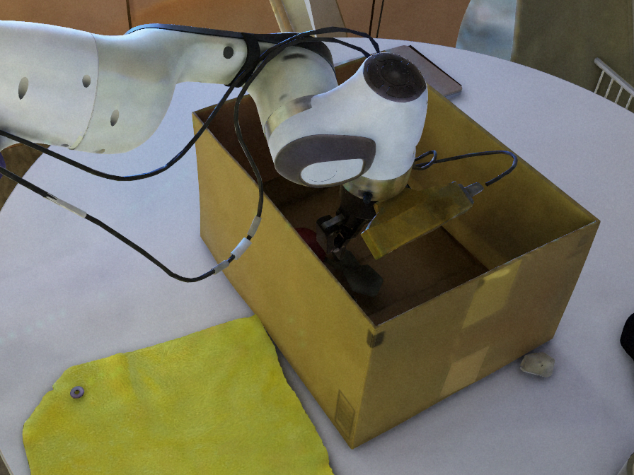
**Question:** From pixel (208, 232), how far is the yellow towel seen at (171, 443)?
**Answer:** Roughly 36.7 cm.

**Question:** How much farther away does pixel (131, 215) sit than the yellow towel seen at (171, 443)?
**Answer:** My estimate is 30.8 cm.

**Question:** Pixel (506, 307) is how far from pixel (442, 220)?
**Answer:** That's roughly 17.1 cm.

**Question:** pixel (208, 232) or pixel (309, 305) nearer to camera
**Answer:** It looks like pixel (309, 305) is nearer.

**Question:** Find the distance between pixel (131, 215) and pixel (504, 149).
**Answer:** I'd say 63.4 cm.

**Question:** How far is pixel (442, 220) from where the picture was taken?
**Answer:** 94.7 cm from the camera.

